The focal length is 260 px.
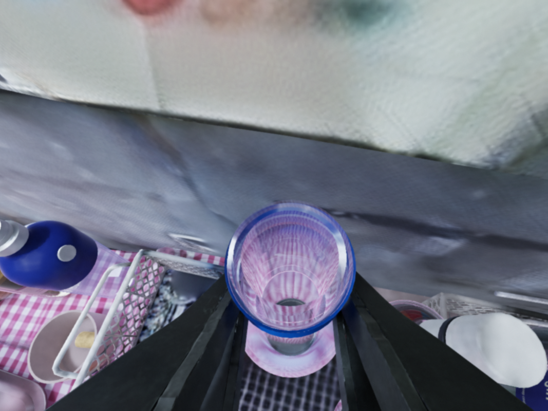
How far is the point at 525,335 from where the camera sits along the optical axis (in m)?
0.12

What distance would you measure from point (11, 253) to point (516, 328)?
1.429 feet

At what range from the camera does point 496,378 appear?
11.6cm

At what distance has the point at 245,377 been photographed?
14.08 inches

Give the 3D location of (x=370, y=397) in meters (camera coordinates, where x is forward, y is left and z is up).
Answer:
(0.070, -0.027, -0.053)

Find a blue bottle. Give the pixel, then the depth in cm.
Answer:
(71, 251), 32.5 cm

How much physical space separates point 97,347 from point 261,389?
0.21m

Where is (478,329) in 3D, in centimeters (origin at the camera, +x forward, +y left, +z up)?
(12.3, -10.3, -6.3)

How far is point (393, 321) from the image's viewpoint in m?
0.05

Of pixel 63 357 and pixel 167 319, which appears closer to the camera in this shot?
pixel 167 319

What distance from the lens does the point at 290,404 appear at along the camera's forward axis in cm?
34.0

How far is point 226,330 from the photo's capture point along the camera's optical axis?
0.06 m

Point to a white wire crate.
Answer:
[174, 280]

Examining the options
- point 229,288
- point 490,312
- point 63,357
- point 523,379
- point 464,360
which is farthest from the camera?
point 63,357

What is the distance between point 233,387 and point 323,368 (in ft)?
1.12

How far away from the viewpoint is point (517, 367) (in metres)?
0.12

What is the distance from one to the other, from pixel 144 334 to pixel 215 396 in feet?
1.28

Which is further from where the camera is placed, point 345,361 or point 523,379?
point 523,379

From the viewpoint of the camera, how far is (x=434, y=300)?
349mm
